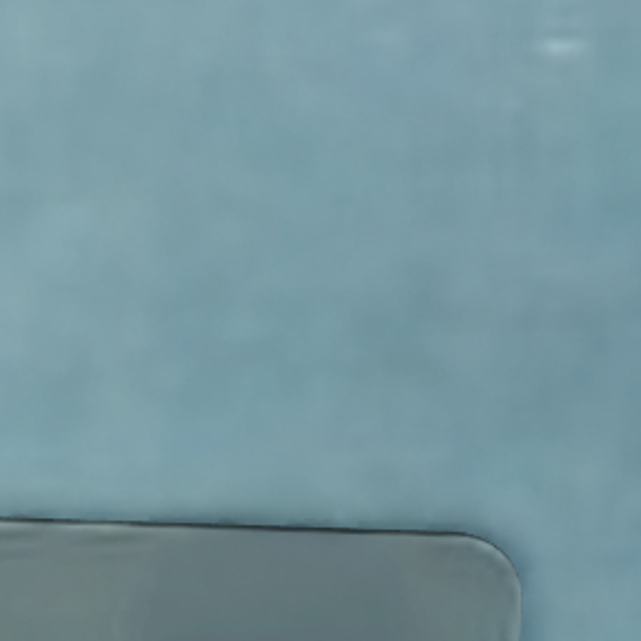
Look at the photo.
camera-to-point (432, 372) distance (millimeters): 316
point (134, 237) distance from point (432, 372) (millimeters): 76
point (134, 237) z distance from camera (millimeters): 310
range to point (52, 27) (millimeters): 297
depth reading for point (504, 183) (millimeters): 302
